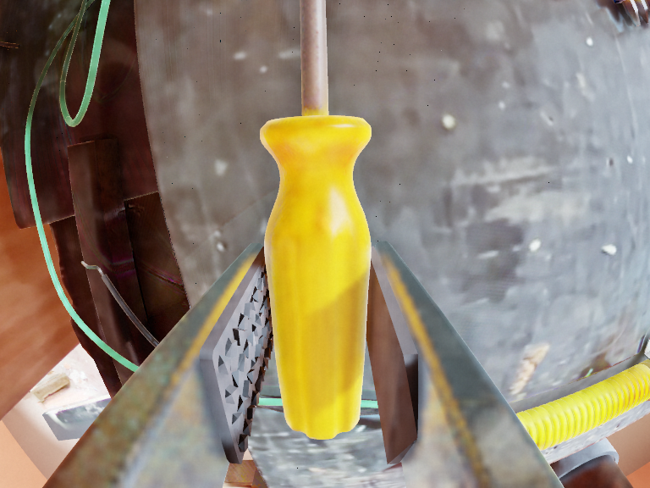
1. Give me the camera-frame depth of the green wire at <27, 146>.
The green wire at <27, 146> sits about 5.1 inches away.
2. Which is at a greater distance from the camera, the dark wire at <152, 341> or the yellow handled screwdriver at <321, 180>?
It's the dark wire.
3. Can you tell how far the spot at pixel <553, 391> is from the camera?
Around 5.5 inches.
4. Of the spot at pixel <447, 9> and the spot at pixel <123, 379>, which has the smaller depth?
I'd say the spot at pixel <447, 9>.
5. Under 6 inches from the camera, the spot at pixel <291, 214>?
yep
